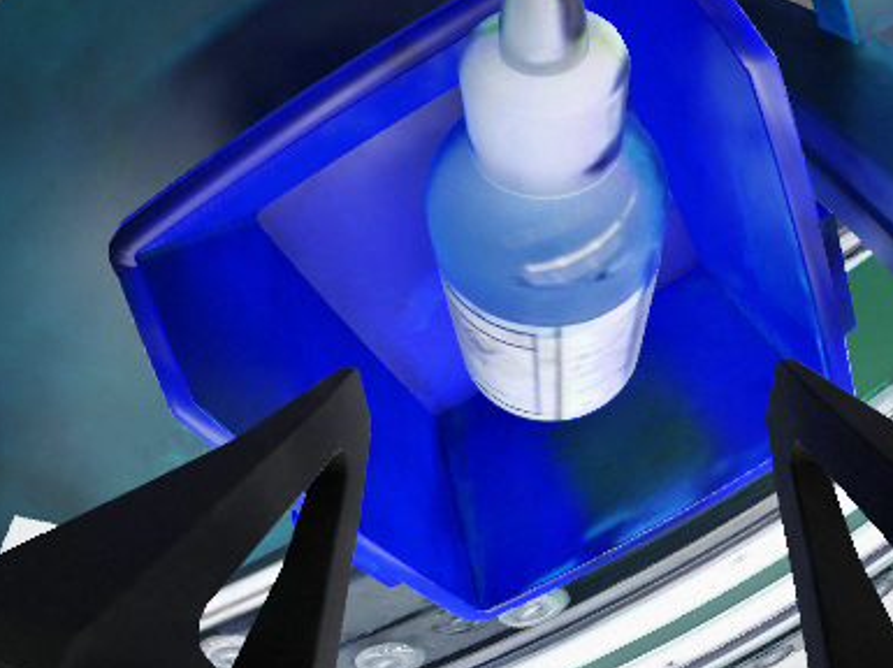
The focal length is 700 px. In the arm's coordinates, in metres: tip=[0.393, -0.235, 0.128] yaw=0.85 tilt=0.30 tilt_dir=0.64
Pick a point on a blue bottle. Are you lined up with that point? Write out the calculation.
Blue bottle: at (583, 298)
Spot straight below the gripper: (521, 291)
Offset right in the picture ≈ 0.013 m
Offset up in the picture ≈ -0.004 m
Picture right, in the arm's axes = (cos(yaw), sin(yaw)) = (cos(0.85), sin(0.85)) = (0.660, 0.751)
Picture up, in the arm's axes = (-sin(yaw), cos(yaw)) = (-0.751, 0.660)
Move = offset right * picture right + offset up * picture up = 0.013 * (0.660, 0.751) + (-0.004) * (-0.751, 0.660) = (0.012, 0.007) m
Target = tip + move = (0.393, -0.235) + (0.012, 0.007) = (0.405, -0.228) m
Length of the move = sqrt(0.012^2 + 0.007^2) = 0.014 m
Lined up (within 0.02 m)? 0.014 < 0.02, so yes
